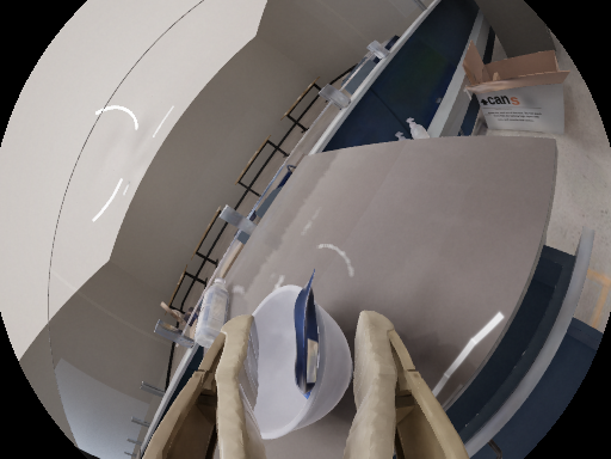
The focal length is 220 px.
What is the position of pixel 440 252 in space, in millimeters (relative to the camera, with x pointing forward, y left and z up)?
(157, -113, -19)

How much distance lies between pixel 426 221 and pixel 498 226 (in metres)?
0.072

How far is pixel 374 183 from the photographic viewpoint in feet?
0.940

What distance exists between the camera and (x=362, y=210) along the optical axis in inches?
10.92

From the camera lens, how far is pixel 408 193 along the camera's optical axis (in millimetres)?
223

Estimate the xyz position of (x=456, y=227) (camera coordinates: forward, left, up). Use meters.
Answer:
(0.154, -0.128, 0.002)

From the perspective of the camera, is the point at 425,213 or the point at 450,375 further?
the point at 425,213

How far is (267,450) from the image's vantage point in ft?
0.516

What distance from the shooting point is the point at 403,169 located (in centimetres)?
24.9

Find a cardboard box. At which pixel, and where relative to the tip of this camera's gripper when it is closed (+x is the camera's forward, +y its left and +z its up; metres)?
[508, 101], offset (0.547, -1.096, 0.744)

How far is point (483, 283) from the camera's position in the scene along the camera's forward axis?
0.371 feet

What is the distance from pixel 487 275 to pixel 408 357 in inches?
3.97

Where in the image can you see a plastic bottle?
[207,330]

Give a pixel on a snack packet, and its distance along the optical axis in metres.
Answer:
[308, 375], 0.086 metres

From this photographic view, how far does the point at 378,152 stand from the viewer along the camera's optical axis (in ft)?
1.041

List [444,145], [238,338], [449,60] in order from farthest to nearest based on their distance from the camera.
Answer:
[449,60] > [444,145] > [238,338]

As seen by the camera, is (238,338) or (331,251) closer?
(238,338)

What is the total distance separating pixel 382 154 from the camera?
30.6cm

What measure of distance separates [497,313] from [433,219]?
0.106 metres

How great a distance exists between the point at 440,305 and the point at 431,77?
1.198 meters
